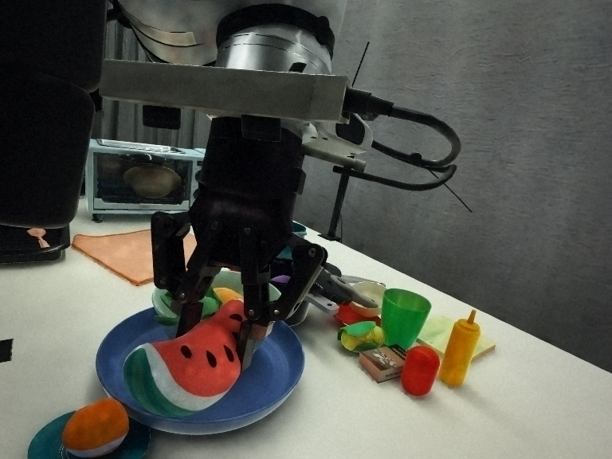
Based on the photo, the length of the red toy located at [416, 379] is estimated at 7 cm.
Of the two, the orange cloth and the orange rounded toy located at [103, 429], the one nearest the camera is the orange rounded toy.
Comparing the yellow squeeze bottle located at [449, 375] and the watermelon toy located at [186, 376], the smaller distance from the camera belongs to the watermelon toy.
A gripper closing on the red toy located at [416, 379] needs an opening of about 4 cm.
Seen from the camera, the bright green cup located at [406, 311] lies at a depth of 54 cm.
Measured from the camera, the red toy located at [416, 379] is 47 cm away.
